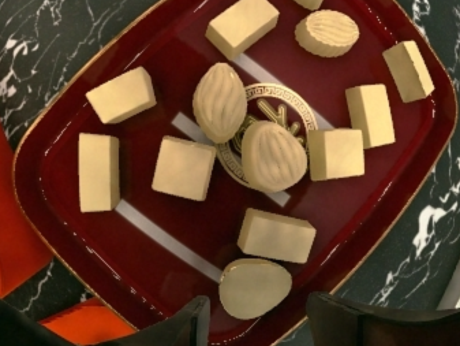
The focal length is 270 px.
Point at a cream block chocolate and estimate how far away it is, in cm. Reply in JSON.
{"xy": [343, 148], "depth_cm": 12.2}
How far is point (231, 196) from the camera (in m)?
0.13
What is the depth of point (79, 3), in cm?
12.6
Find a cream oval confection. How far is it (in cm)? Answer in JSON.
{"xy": [224, 92], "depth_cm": 11.6}
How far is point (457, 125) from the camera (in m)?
0.15
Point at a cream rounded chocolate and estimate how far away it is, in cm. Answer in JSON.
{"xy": [264, 290], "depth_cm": 11.9}
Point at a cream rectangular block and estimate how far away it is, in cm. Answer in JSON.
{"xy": [247, 25], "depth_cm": 11.9}
